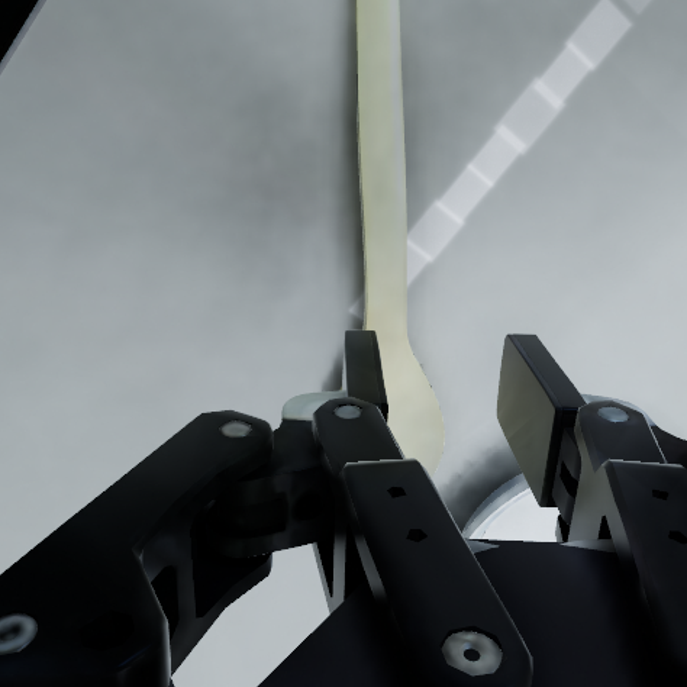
Given point x=87, y=551 and the cream utensil at pixel x=416, y=410, the farther one from the lens is the cream utensil at pixel x=416, y=410.
Given point x=348, y=558 and point x=577, y=434, the farther one from the lens is point x=577, y=434.
Given point x=531, y=563 and point x=236, y=518, the farther one from the lens is point x=236, y=518.
Measured from the camera, point x=415, y=499 is 97mm away.
